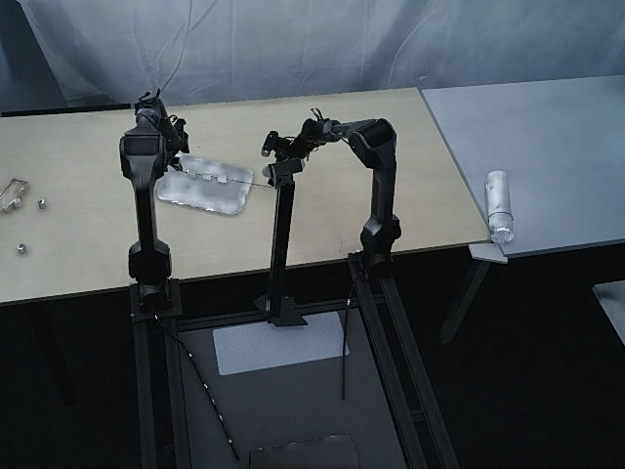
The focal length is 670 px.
Query: Given point x=121, y=379 and the tray at pixel x=232, y=195, return the one farther from the camera. Return JSON.
Result: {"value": "point x=121, y=379"}
Query: Looking at this photo, what's the depth of point x=316, y=230 (m)? Return JSON.
Result: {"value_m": 1.94}
Query: Is the separation between the white roll at pixel x=497, y=223 and the camera under 0.82 m? Return JSON.
Result: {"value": false}
Query: Camera-to-point x=73, y=320 range (m)? Return JSON.
Result: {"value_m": 2.52}
Query: Is point x=613, y=457 less than 2 m out from the lens? Return JSON.
Result: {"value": false}
Query: Estimate the distance from the camera to point x=168, y=296. Answer in m. Return JSON.
Result: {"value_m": 1.71}
Query: Is the separation between point x=552, y=100 and the camera under 2 m? Return JSON.
Result: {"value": false}
Query: Under 6 m from the camera, point x=512, y=366? Return JSON.
Result: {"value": true}
